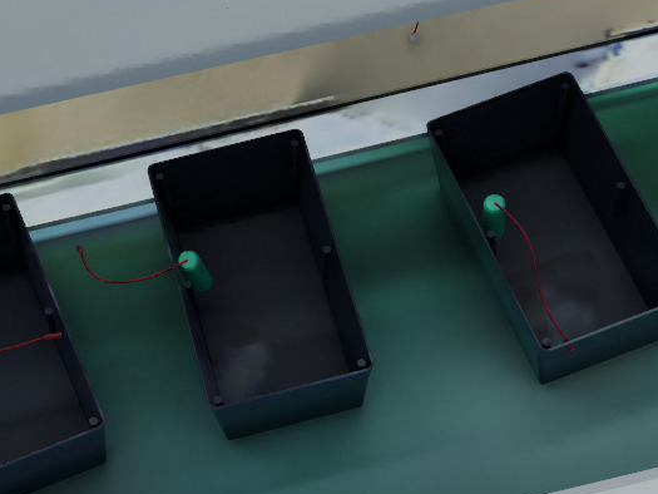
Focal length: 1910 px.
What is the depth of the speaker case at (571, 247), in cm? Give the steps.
Real span ≈ 27.7 cm
Edge pixels: (494, 96), (625, 353)
Span in the image = sqrt((625 - 494)^2 + (353 - 96)^2) = 288 px
Distance = focal length * real span / span in the image = 1910 * 27.7 / 288 = 183.7 cm
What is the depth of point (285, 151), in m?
1.837
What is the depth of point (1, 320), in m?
1.855
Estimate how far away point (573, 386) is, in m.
1.795
